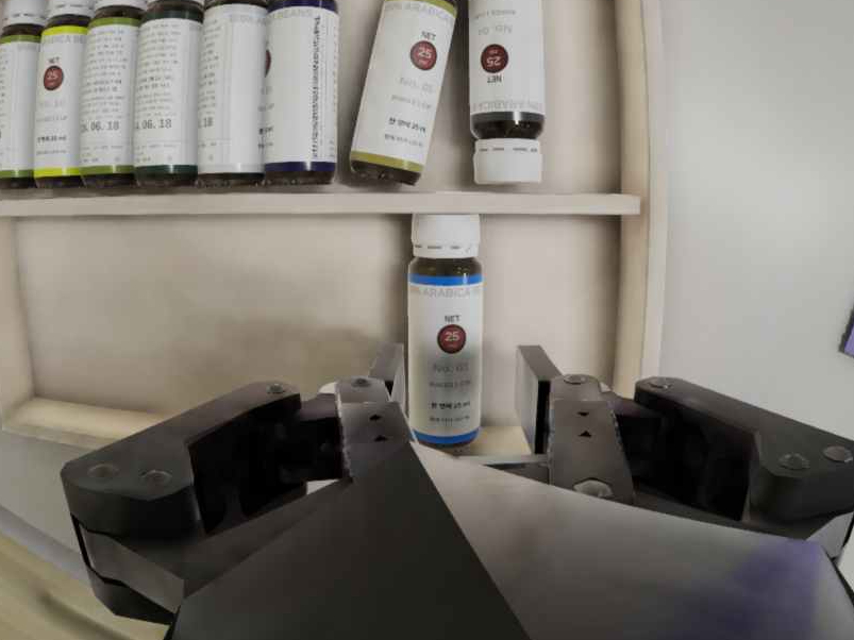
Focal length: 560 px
> To center pixel (541, 216) on the gripper's axis, what sideways and vertical motion is required?
1 inch to the right, 2 inches up
> Depth of pixel (541, 216) from the viewer?
8 inches
